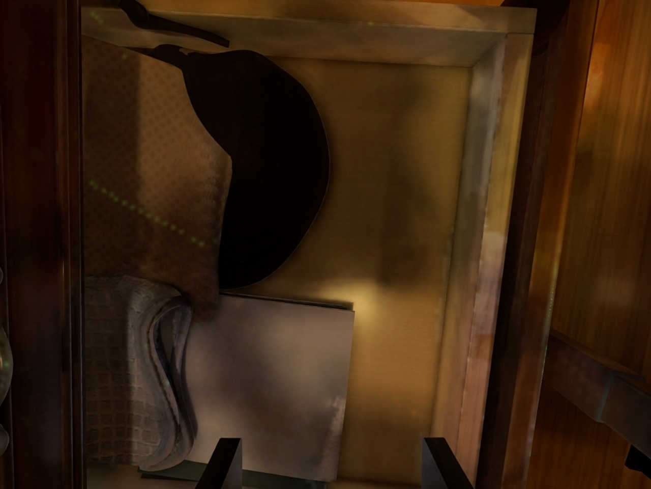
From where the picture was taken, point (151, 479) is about 35 centimetres away.
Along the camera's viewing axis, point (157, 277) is 32 centimetres out.
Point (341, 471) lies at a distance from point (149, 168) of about 35 centimetres.
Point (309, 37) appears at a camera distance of 28 centimetres.
